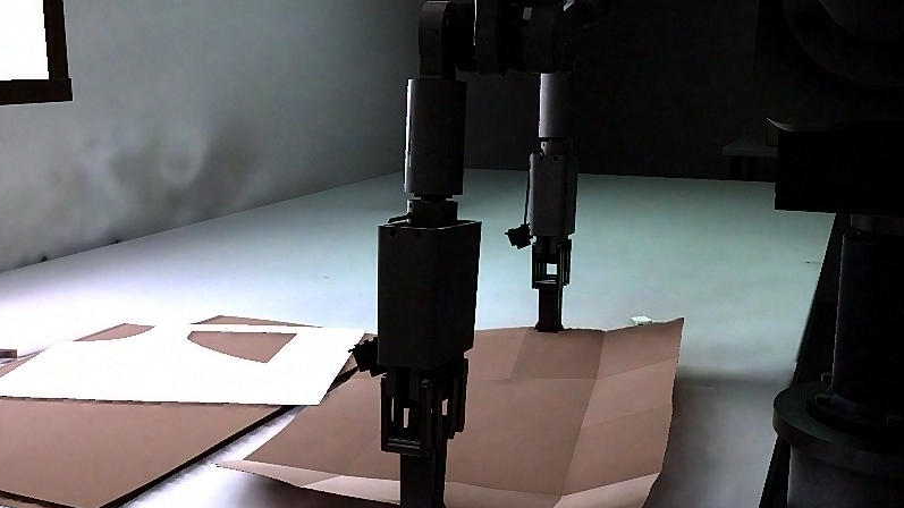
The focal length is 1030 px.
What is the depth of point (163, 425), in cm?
100.2
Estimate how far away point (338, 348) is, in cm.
125.6
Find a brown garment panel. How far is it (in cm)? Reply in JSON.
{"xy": [543, 430], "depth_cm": 97.5}
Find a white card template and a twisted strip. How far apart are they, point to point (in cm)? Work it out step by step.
White card template: pixel (137, 373), depth ≈ 115.7 cm
Twisted strip: pixel (3, 352), depth ≈ 124.3 cm
Offset across the image ≈ 19.1 cm
Depth offset = 124.3 − 115.7 = 8.6 cm
Distance = √(offset across the image² + depth offset²) = √(19.1² + 8.6²) = 20.9 cm
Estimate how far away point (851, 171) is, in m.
0.568
